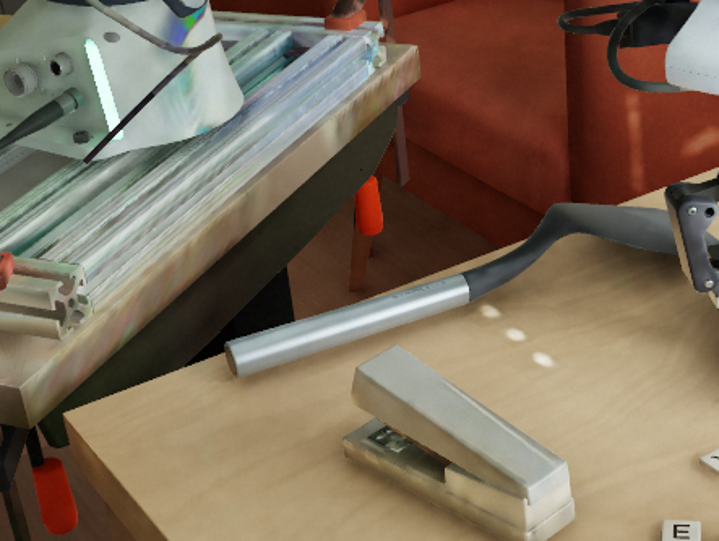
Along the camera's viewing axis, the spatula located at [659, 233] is 101.6 cm out.
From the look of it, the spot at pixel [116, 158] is 120.4 cm from the camera.
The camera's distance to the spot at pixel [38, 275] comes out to 105.9 cm.
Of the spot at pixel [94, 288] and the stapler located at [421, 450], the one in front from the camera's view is the stapler located at [421, 450].
